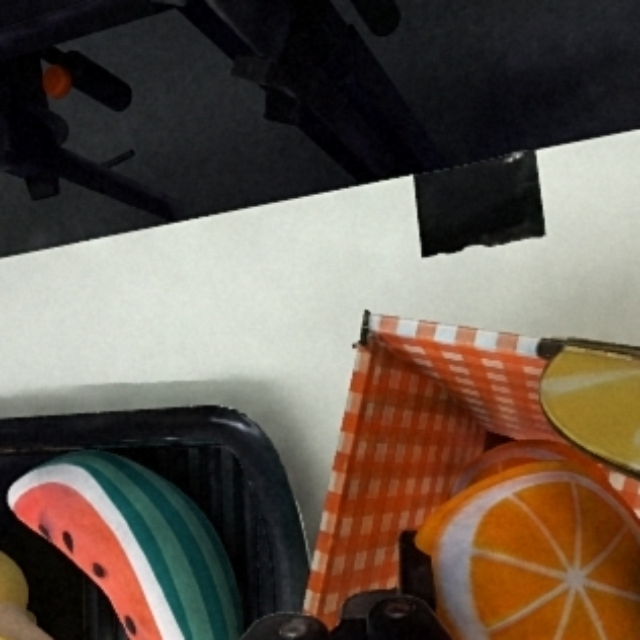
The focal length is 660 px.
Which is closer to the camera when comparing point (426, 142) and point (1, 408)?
point (1, 408)

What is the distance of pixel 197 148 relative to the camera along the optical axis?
4.355 feet

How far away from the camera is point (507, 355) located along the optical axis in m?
0.157

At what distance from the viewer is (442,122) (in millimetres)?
1121

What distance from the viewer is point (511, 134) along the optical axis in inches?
42.01

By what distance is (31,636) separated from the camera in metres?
0.286

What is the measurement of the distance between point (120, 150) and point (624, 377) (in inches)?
54.71

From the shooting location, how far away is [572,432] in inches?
4.87

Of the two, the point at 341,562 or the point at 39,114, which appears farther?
the point at 39,114

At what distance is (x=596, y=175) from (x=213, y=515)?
0.212 meters

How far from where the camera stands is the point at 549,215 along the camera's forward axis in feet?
0.832

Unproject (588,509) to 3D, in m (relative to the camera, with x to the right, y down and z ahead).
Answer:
(0.060, 0.042, 0.139)

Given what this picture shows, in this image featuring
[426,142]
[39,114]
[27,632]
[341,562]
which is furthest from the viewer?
[426,142]

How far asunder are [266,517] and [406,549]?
117mm

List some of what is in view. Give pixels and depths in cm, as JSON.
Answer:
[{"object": "watermelon slice", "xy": [108, 531], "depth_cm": 25.7}]

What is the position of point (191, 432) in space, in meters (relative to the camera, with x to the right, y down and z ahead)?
(-0.051, 0.047, 0.272)

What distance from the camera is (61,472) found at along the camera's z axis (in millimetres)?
280

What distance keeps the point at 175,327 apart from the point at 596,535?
22.9cm
